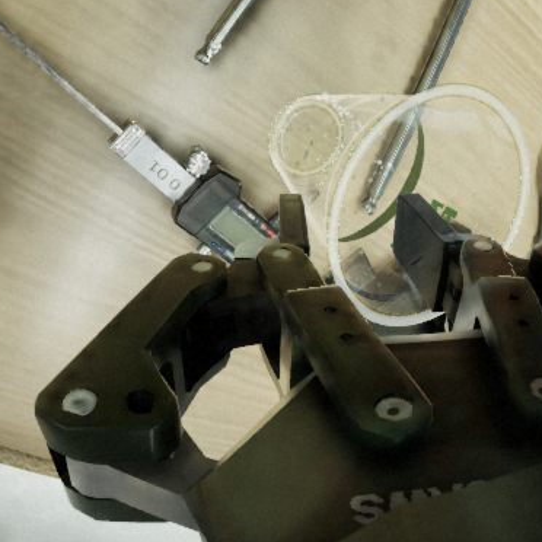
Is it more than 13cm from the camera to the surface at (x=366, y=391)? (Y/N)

N

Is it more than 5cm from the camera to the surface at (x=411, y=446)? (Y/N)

Y

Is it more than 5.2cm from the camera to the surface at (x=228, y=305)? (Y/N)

Y

